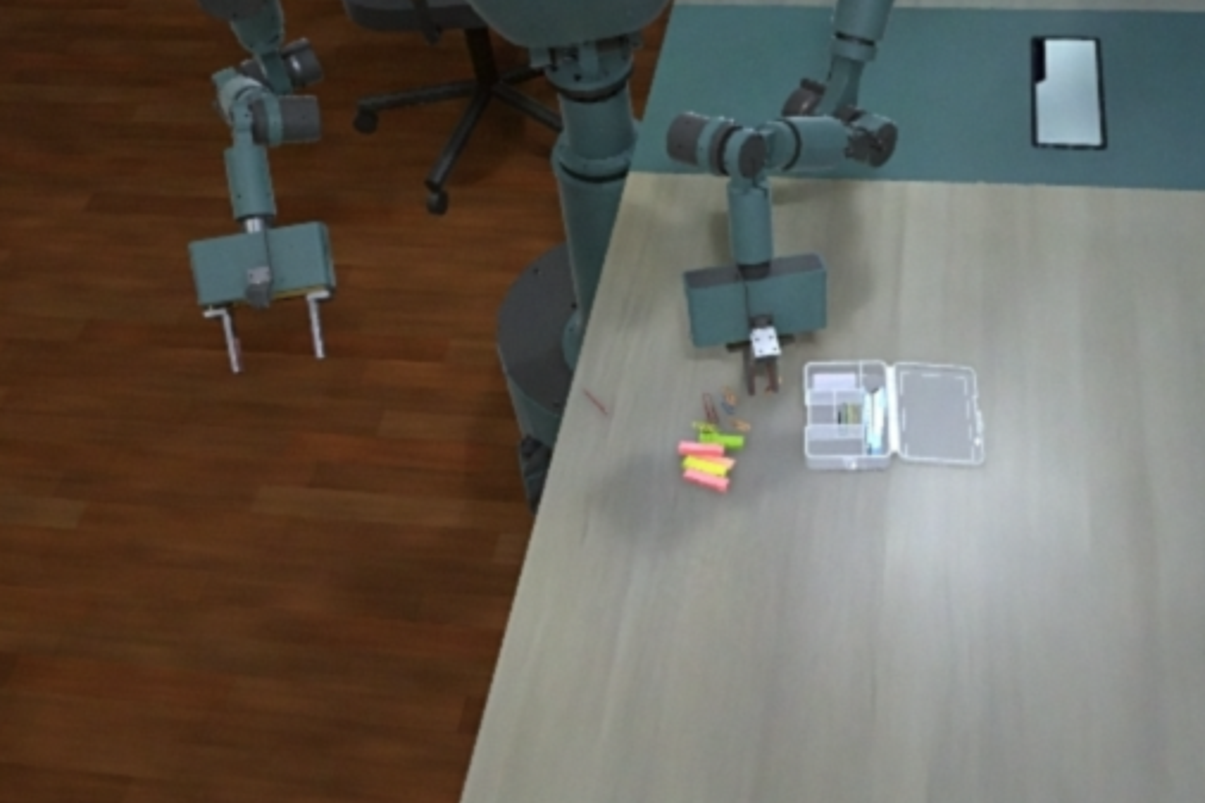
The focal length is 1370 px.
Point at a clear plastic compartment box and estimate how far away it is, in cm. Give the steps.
Pixel: (925, 396)
Opposite edges: (807, 414), (981, 414)
Apparent size = 981 - 807 = 174 px
Real size ≈ 19.8 cm
Distance = focal length * real size / apparent size = 1370 * 19.8 / 174 = 155.9 cm
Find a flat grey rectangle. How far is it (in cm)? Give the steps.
Pixel: (1068, 115)
Opposite edges: (1035, 92), (1097, 92)
Apparent size = 1097 - 1035 = 62 px
Real size ≈ 8.5 cm
Distance = focal length * real size / apparent size = 1370 * 8.5 / 62 = 187.8 cm
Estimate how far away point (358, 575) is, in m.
2.408
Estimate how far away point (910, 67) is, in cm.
200.0
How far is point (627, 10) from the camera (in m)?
1.694
